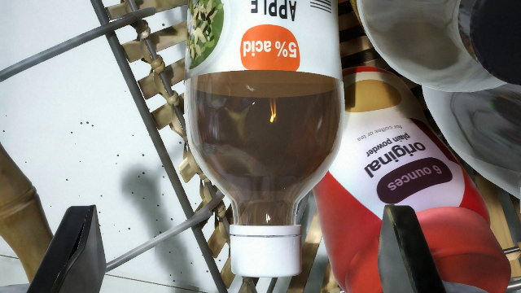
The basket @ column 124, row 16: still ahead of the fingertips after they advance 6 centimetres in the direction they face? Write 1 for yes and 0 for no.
1
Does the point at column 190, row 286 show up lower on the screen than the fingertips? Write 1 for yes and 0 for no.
1.
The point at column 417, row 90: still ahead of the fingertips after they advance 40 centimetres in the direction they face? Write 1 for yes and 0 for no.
0
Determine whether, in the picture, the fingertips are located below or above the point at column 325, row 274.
The fingertips appear above the point at column 325, row 274 in the picture.
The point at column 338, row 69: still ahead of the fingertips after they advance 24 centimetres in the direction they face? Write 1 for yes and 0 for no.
0
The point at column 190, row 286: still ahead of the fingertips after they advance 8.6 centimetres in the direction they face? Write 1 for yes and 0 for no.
1
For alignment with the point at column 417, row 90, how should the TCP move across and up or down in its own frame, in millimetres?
You'd move 93 millimetres to the right and 52 millimetres down.
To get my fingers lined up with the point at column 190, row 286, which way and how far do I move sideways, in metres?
Estimate: 0.043 metres to the left.
